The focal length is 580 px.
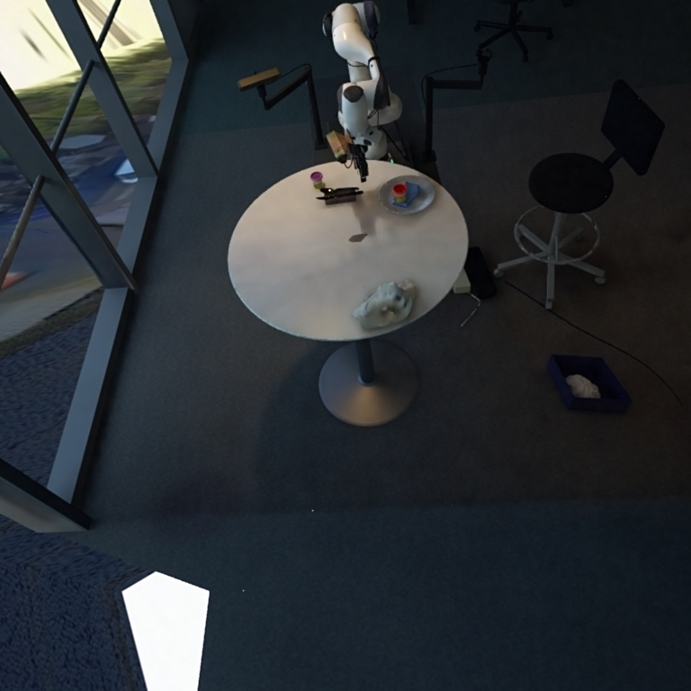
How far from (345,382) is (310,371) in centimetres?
22.1

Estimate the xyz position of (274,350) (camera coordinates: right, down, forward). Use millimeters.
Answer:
(-402, 28, 3284)

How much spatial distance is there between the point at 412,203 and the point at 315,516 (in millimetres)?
1499

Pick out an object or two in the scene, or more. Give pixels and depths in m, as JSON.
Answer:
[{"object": "crumpled cloth towel", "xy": [380, 300], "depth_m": 1.929}, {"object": "white paper plate", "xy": [427, 192], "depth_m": 2.269}, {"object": "blue open box", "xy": [605, 403], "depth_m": 2.779}, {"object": "swivel chair", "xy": [579, 191], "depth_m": 2.774}, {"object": "black case", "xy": [476, 256], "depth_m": 3.430}]

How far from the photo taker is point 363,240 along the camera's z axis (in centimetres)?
218.3

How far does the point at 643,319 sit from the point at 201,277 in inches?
102.16

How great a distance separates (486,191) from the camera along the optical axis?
3795 millimetres

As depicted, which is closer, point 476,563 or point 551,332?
point 476,563

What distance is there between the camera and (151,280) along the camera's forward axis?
12.132 feet

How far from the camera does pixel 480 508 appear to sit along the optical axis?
2660 mm

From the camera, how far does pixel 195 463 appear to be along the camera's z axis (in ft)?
9.680

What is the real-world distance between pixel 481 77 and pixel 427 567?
204.8cm

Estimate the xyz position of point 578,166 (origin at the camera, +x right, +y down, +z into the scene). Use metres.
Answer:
(1.159, -0.887, 2.867)

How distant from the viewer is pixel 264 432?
300.4 cm

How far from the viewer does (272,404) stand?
309.2 cm

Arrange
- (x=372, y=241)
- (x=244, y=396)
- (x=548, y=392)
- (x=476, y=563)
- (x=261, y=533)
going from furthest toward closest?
(x=244, y=396) > (x=548, y=392) > (x=261, y=533) > (x=476, y=563) > (x=372, y=241)

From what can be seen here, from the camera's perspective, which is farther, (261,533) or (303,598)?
(261,533)

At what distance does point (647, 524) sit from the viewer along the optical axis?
254.0cm
